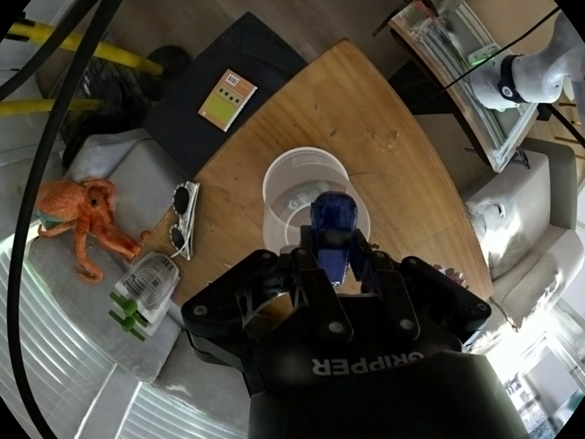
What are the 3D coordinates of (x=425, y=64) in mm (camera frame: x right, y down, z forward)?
(367, -429, 478)

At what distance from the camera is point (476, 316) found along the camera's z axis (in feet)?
0.238

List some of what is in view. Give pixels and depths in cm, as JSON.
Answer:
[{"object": "book", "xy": [227, 89], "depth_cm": 71.2}, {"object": "white sunglasses", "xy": [183, 206], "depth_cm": 29.9}]

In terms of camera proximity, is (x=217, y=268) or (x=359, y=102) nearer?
(x=359, y=102)

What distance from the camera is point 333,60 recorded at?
0.249 meters

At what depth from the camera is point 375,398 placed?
0.030m

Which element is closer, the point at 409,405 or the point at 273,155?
the point at 409,405

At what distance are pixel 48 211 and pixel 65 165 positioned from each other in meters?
0.441

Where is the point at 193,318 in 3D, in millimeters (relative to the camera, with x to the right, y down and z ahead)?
(-34, 34, 72)

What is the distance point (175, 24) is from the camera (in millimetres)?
900

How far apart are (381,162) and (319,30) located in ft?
3.693

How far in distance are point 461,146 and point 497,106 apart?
930mm

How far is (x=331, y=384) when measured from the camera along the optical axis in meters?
0.036

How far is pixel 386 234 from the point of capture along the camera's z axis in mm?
336

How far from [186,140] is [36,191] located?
864mm

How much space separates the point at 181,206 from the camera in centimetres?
30.0

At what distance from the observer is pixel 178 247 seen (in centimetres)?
33.0

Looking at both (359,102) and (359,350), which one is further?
(359,102)
